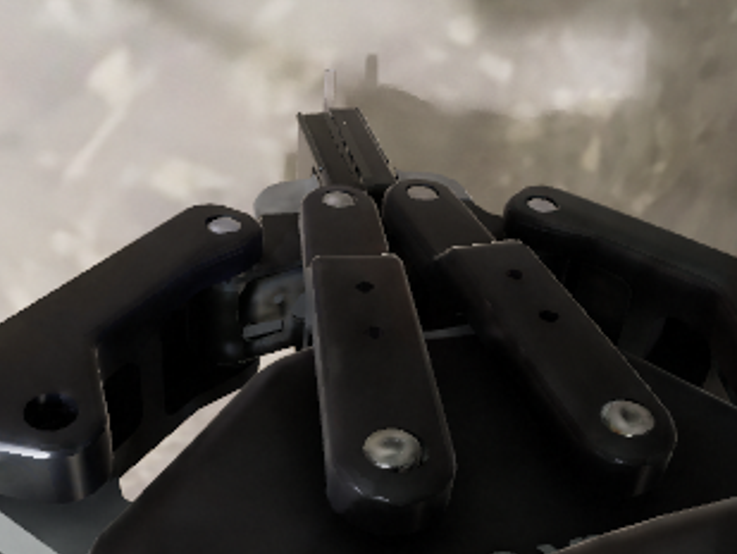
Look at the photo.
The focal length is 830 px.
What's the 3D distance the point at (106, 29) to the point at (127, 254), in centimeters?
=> 8.9 centimeters
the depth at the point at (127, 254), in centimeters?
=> 10.9 centimeters
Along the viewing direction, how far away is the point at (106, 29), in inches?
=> 6.9 inches
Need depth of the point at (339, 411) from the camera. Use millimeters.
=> 81 millimeters
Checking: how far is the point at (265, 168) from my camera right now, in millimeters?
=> 204 millimeters
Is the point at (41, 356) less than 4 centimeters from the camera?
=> Nope
